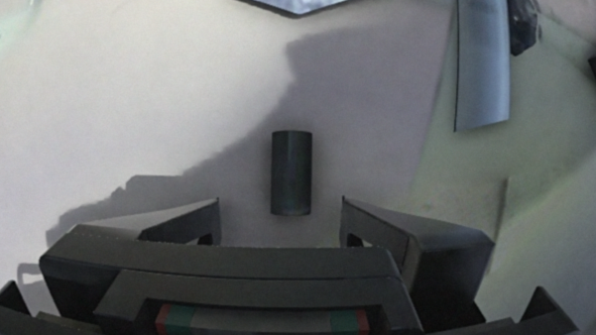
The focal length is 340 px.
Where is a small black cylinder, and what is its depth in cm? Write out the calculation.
Pixel: (293, 145)
Edges: (290, 216), (292, 130)
Span in the image = sqrt((292 - 290)^2 + (216 - 130)^2) = 86 px
Actual span: about 3.6 cm
Depth = focal length * actual span / span in the image = 340 * 3.6 / 86 = 14.2 cm
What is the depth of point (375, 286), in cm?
4.6
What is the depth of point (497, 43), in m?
0.158
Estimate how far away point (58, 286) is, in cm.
5.2
